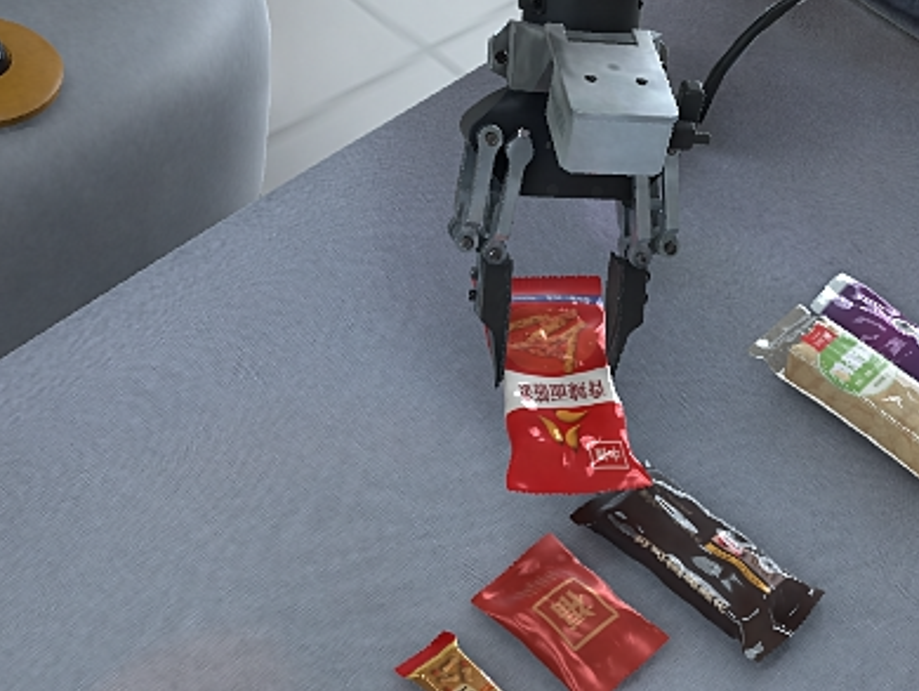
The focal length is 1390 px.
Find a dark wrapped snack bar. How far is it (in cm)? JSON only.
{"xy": [717, 593], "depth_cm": 65.7}
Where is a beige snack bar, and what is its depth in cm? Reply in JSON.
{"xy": [896, 413], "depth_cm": 73.1}
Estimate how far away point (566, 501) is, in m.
0.687
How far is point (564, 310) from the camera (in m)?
0.658
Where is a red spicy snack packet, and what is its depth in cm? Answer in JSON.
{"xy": [552, 423], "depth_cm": 61.7}
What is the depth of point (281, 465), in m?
0.661
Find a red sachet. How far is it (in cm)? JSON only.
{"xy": [604, 654], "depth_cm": 63.2}
